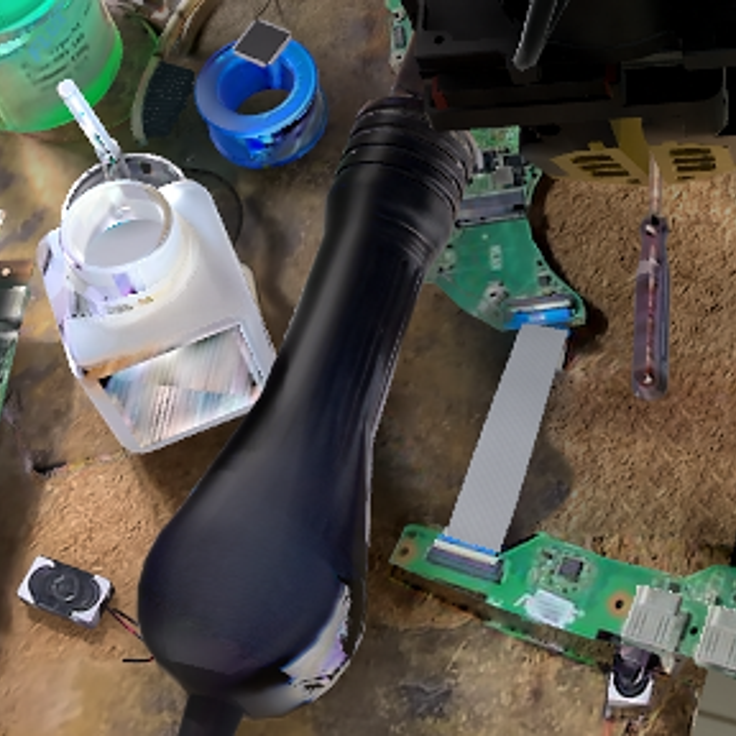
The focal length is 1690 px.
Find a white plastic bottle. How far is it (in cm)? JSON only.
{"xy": [180, 351], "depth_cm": 46.2}
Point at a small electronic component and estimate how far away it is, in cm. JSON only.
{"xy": [637, 691], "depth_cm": 43.8}
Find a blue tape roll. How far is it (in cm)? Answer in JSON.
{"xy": [215, 100], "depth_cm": 53.9}
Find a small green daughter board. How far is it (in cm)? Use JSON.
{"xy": [589, 591], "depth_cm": 45.2}
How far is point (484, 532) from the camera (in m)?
0.462
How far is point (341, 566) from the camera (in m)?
0.436
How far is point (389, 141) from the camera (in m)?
0.491
